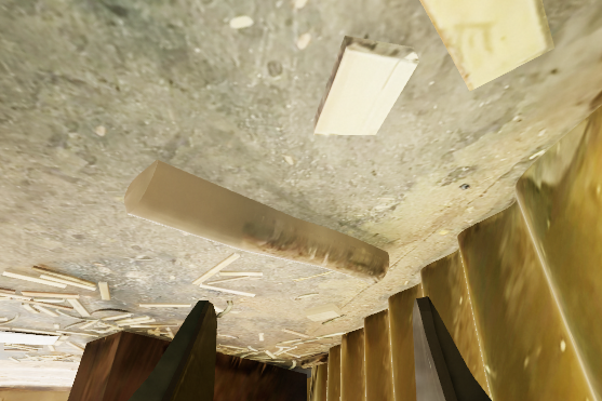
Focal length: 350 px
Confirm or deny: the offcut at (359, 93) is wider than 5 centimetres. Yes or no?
no
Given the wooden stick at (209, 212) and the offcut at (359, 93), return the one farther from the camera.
My answer is the wooden stick.
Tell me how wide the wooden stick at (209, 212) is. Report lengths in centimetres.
Around 3.5 centimetres, I'd say.
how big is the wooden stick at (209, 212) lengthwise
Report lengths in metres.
close to 0.207 metres
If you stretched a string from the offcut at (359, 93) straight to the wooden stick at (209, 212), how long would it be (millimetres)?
Best guess: 117 millimetres.
